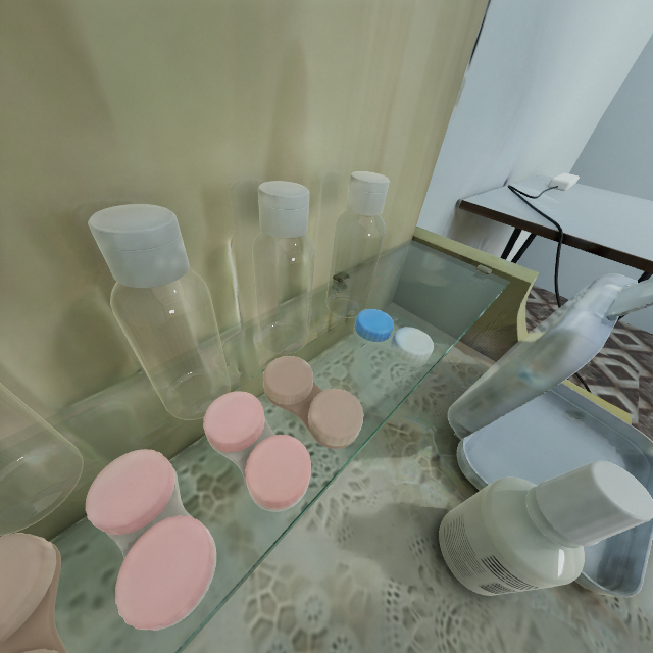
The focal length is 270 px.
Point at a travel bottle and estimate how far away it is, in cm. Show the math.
Pixel: (290, 323)
Edge pixels: (255, 292), (311, 292)
Size in pixels = 311 - 255 = 56 px
Actual size ≈ 3.0 cm
Depth = focal length · actual size / size in pixels = 270 · 3.0 / 56 = 14.5 cm
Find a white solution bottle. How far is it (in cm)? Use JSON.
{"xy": [512, 556], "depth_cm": 12.4}
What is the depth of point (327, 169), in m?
0.172
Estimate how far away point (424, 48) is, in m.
0.181
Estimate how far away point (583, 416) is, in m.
0.263
